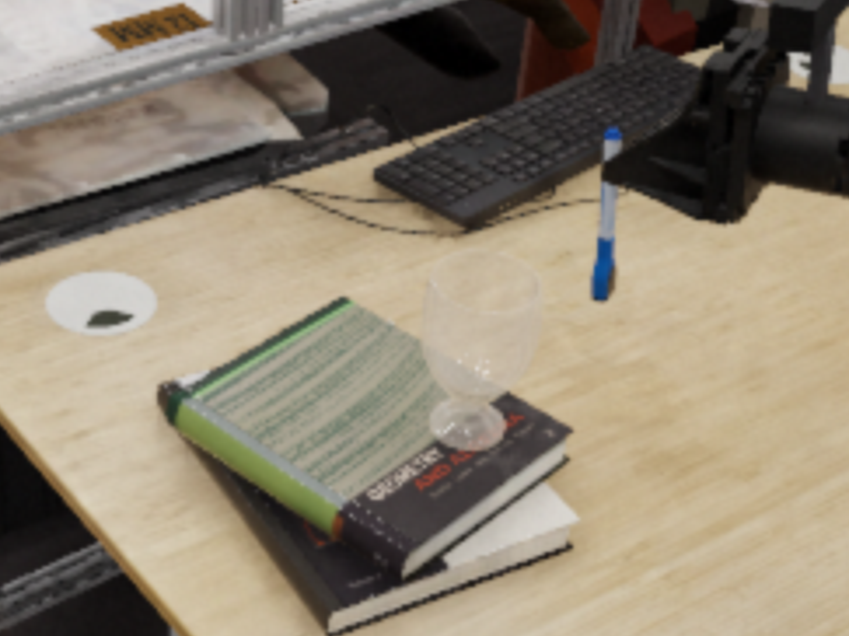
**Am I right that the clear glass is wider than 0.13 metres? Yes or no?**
no

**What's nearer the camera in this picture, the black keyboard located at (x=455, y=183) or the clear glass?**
the clear glass

